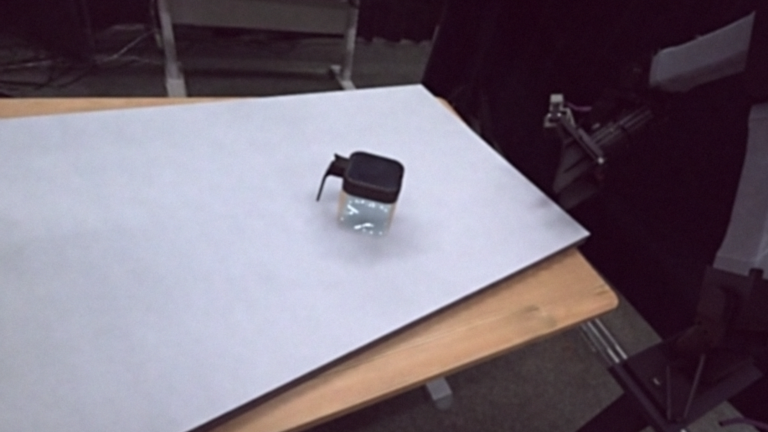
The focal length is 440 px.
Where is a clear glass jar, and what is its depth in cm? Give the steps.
Position in the image: (373, 174)
Endpoints: (347, 232), (370, 153)
Apparent span = sqrt((370 - 347)^2 + (232 - 153)^2) = 82 px
Real span: about 11.1 cm
Depth = focal length * real span / apparent span = 440 * 11.1 / 82 = 59.6 cm
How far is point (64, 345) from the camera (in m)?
0.405
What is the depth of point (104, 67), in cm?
184.3
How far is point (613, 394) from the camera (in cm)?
135.4
